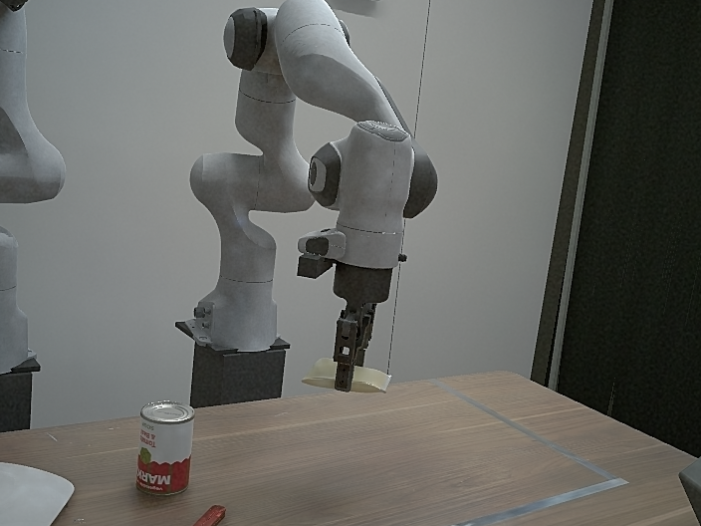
Camera distance of pixel 295,447? Answer in meters. 1.19 m
the depth at pixel 386,478? Answer in meters. 1.12 m
Where along the depth axis is pixel 14,77, counting from the camera? Answer in meters. 1.26 m
Is pixel 594,465 nearer the camera than pixel 280,202 is? Reply YES or NO. YES
Which is nearer to the camera, would you say: pixel 671,255 or pixel 335,31? pixel 335,31
